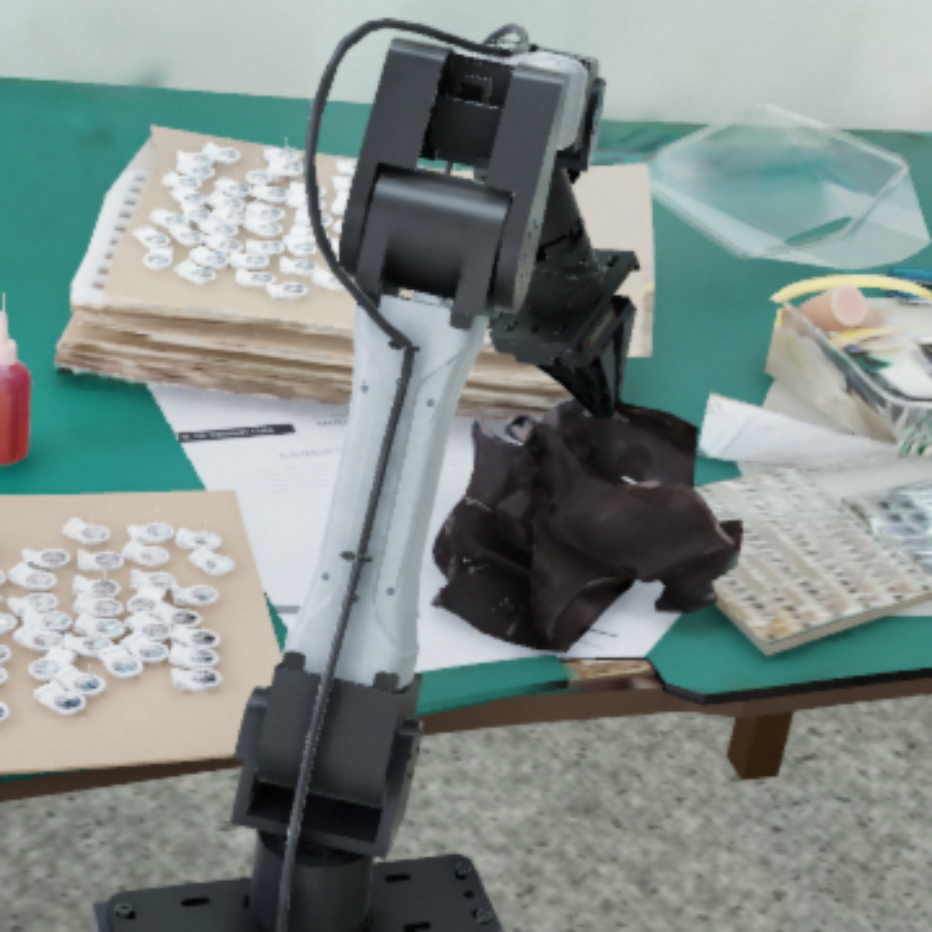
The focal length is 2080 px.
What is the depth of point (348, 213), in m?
1.029
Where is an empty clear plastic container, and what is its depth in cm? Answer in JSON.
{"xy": [762, 172], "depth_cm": 209.9}
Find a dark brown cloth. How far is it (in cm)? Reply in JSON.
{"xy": [526, 586], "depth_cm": 143.1}
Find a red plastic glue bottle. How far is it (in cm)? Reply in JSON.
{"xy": [3, 415], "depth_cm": 145.9}
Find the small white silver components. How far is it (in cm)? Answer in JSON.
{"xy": [216, 226], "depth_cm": 165.8}
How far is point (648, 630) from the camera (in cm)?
143.2
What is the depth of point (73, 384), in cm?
160.3
